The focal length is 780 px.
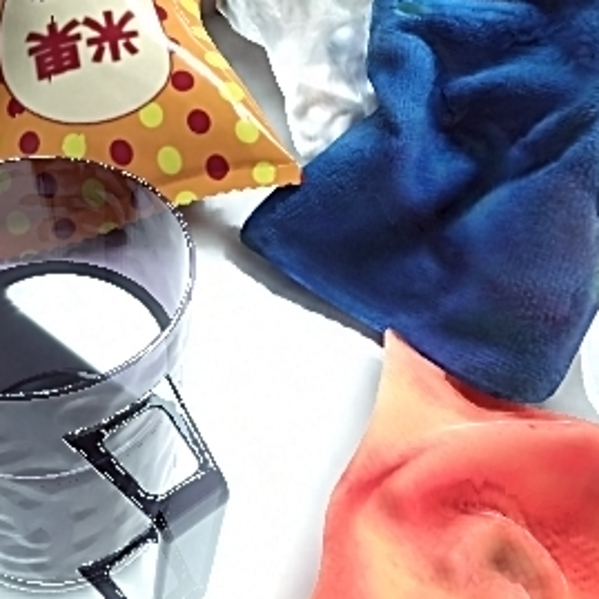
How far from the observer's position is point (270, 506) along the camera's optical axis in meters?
0.260

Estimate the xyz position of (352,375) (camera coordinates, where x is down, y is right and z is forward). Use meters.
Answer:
(0.026, 0.018, 0.298)

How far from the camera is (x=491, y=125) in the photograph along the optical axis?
0.965 feet

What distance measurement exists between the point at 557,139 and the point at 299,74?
0.141 meters

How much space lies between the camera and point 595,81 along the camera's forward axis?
0.289m

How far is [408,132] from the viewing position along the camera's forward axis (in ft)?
0.995

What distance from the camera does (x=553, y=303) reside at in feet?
0.966

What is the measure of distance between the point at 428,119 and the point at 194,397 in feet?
0.440

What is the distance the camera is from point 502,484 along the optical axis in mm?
254

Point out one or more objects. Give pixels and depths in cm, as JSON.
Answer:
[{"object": "blue cloth", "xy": [504, 103], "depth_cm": 29.3}, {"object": "clear dark cup", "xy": [74, 359], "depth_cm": 21.0}]

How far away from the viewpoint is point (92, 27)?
0.301m

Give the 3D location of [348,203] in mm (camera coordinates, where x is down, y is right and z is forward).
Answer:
(-39, 19, 315)

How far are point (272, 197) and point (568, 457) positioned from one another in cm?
14.5

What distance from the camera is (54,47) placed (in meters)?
0.301
